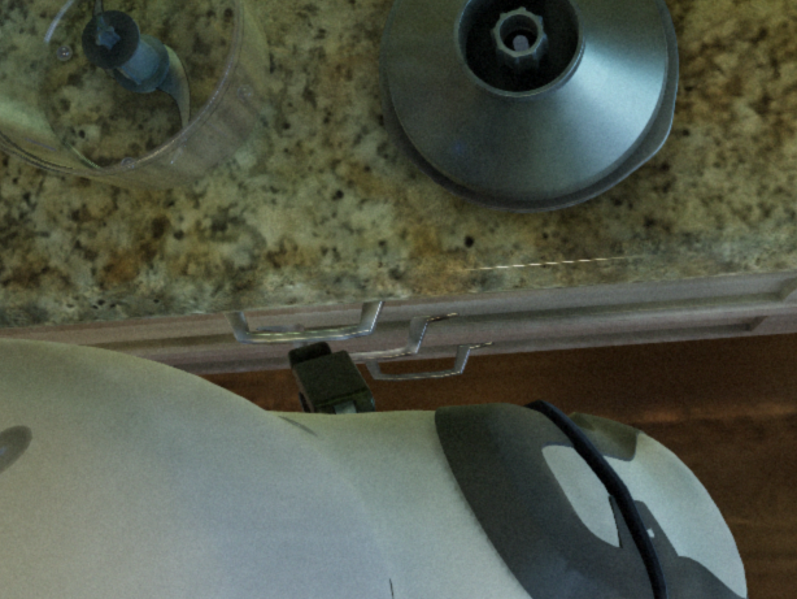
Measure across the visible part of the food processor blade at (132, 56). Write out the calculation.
Real span ~ 3.1 cm
Opposite edges: (107, 74), (157, 39)
Span in the image = sqrt((157 - 107)**2 + (74 - 39)**2) = 61 px
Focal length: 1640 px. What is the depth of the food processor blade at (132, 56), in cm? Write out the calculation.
Distance = focal length * real span / span in the image = 1640 * 3.1 / 61 = 83.3 cm
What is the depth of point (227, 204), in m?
0.80
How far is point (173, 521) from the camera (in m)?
0.25
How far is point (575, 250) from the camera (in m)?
0.76
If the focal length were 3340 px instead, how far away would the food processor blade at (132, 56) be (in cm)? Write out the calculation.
Distance = focal length * real span / span in the image = 3340 * 3.1 / 61 = 169.7 cm
